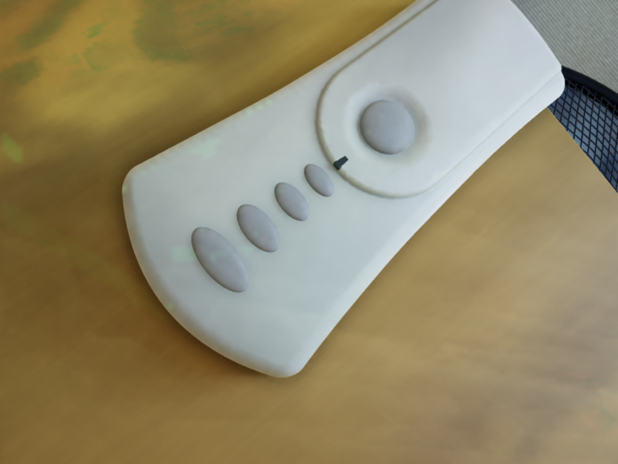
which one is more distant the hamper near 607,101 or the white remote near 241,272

The hamper

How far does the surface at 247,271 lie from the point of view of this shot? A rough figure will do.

7 inches

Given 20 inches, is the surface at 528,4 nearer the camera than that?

No

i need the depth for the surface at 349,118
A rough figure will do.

7 inches

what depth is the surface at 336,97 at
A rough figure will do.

7 inches

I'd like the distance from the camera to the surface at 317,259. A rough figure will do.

7 inches

